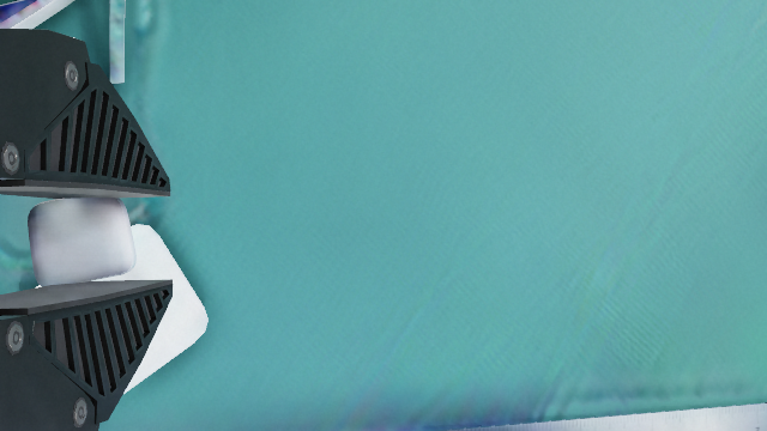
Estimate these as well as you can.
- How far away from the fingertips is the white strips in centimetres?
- 7.9 cm
